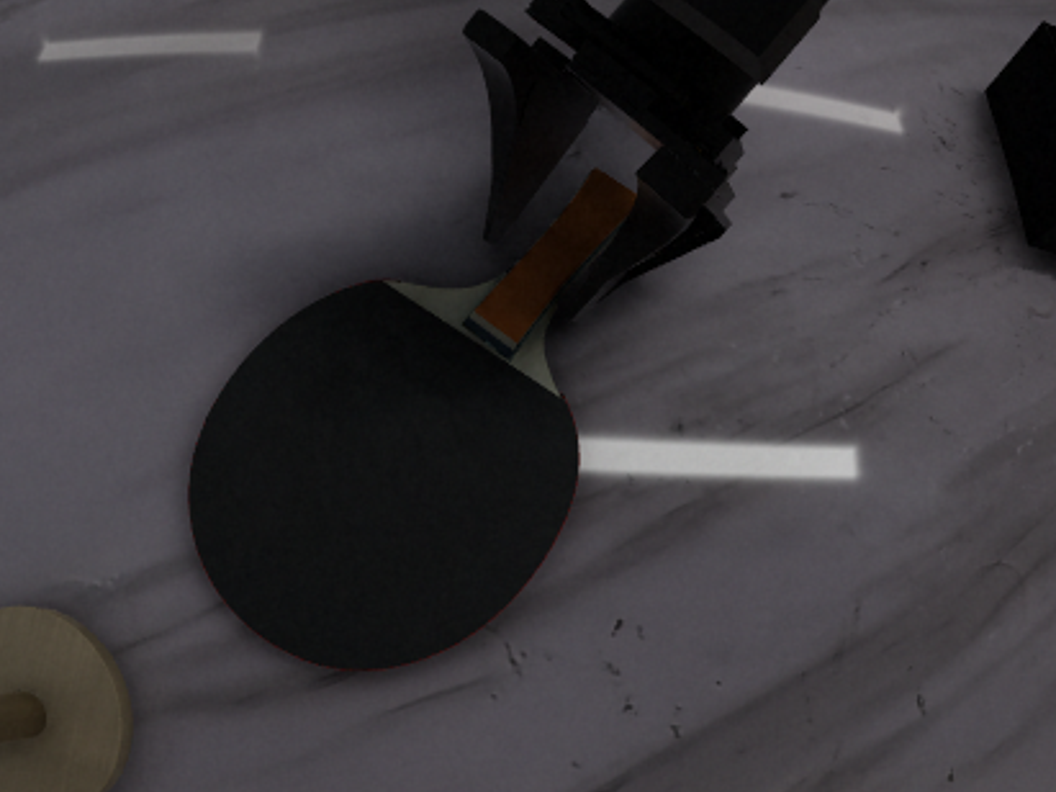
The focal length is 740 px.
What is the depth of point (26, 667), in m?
0.245
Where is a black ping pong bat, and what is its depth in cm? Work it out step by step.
Pixel: (399, 464)
Edge pixels: (372, 280), (520, 591)
Apparent size = sqrt((520 - 372)^2 + (591 - 280)^2) = 344 px
True size ≈ 14.3 cm
Depth = focal length * true size / apparent size = 740 * 14.3 / 344 = 30.8 cm
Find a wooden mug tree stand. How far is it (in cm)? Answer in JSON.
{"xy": [26, 723], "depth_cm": 22.4}
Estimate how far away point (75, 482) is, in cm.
28.7
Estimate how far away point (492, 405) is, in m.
0.299
